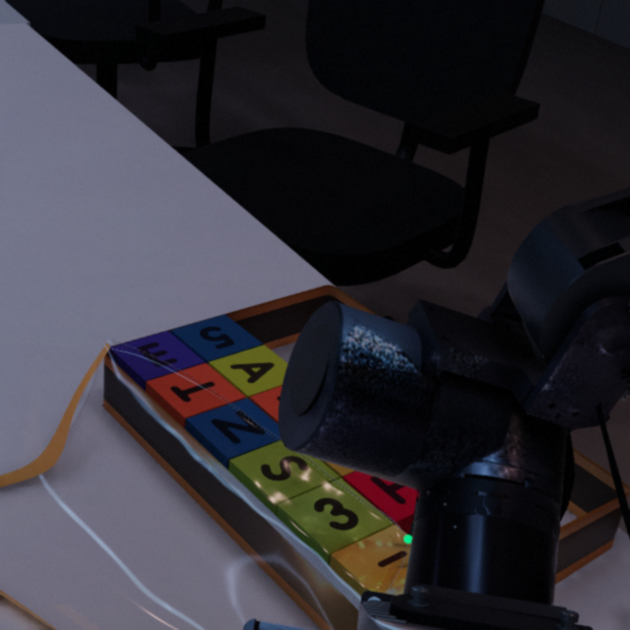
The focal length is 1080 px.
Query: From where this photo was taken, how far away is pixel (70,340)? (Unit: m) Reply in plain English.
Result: About 0.871 meters.
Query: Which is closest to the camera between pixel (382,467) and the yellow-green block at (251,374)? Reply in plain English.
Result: It looks like pixel (382,467) is nearer.
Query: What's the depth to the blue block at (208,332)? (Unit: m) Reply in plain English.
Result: Maybe 0.804 meters.
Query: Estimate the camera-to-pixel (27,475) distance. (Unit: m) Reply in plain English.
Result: That's 0.707 meters.
